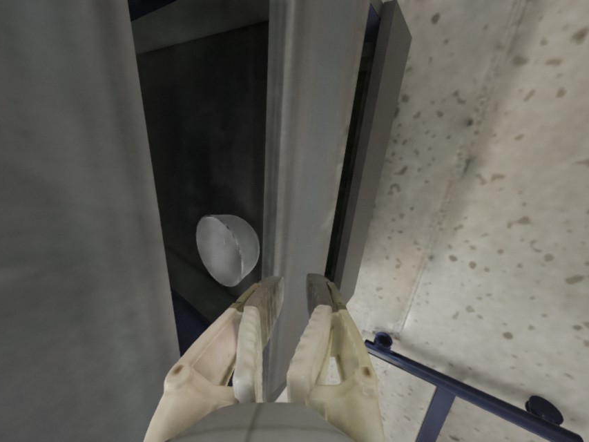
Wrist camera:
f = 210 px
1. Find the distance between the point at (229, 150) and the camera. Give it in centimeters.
Around 38.8 centimeters
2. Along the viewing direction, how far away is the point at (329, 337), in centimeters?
Around 10.6 centimeters
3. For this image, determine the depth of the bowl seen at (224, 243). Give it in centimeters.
Around 42.9 centimeters
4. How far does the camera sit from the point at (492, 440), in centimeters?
Around 61.2 centimeters
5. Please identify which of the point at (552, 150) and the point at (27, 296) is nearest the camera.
The point at (27, 296)
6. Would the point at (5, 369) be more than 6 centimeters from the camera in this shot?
Yes
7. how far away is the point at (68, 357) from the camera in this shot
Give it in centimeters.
Around 11.4 centimeters
